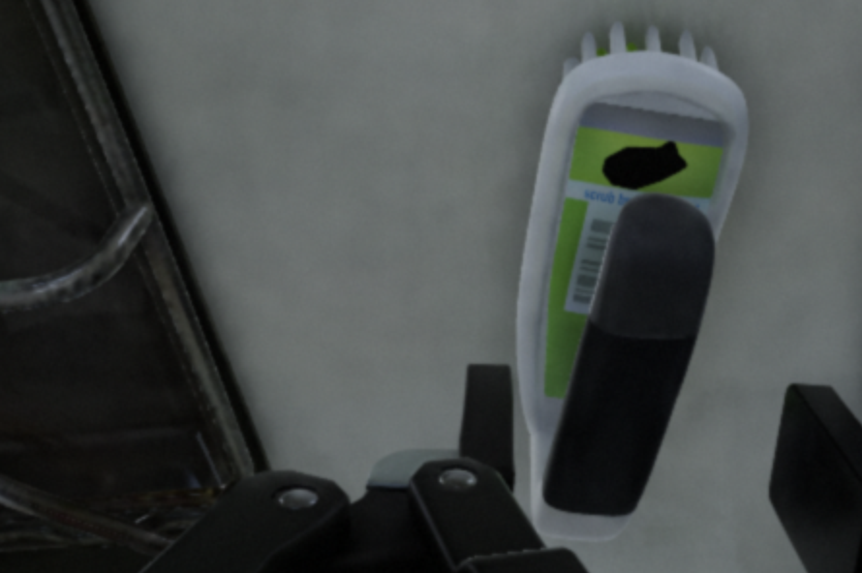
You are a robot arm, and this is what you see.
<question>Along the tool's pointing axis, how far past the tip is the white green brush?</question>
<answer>0.9 cm</answer>
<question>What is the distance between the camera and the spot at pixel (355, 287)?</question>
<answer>25.8 cm</answer>
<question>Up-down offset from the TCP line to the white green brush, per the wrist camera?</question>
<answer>up: 3.3 cm</answer>
